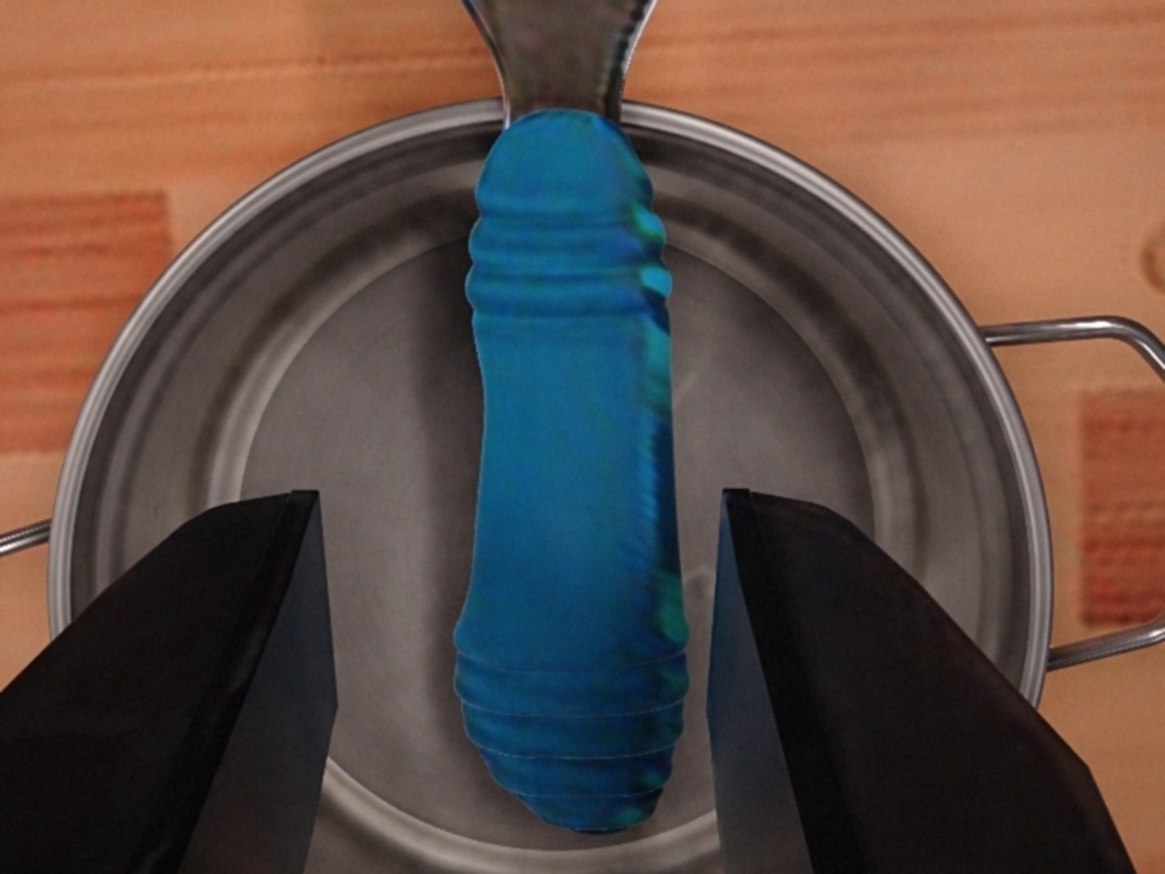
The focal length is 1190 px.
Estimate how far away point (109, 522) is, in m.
0.12
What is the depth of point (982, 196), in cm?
14.4
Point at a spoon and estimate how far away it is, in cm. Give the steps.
Position in the image: (590, 580)
Edges: (484, 418), (673, 418)
Span in pixels = 673 - 484 = 189 px
Physical span ~ 1.8 cm
Depth = focal length * physical span / span in pixels = 1190 * 1.8 / 189 = 11.3 cm
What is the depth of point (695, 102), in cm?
14.3
